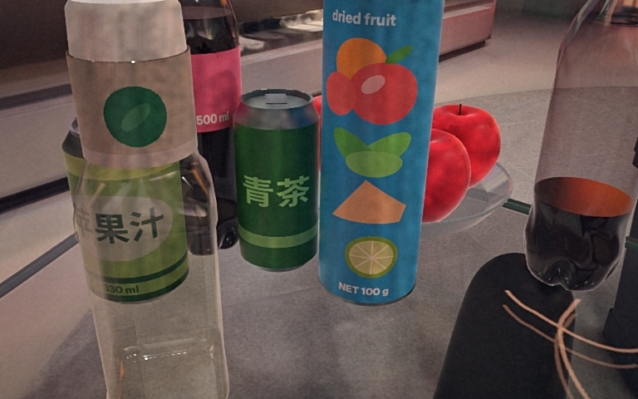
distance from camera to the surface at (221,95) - 38 centimetres
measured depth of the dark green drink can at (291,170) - 37 centimetres
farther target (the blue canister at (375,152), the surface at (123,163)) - the blue canister at (375,152)
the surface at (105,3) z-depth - 21 centimetres
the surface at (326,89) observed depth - 34 centimetres
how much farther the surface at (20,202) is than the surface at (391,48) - 104 centimetres
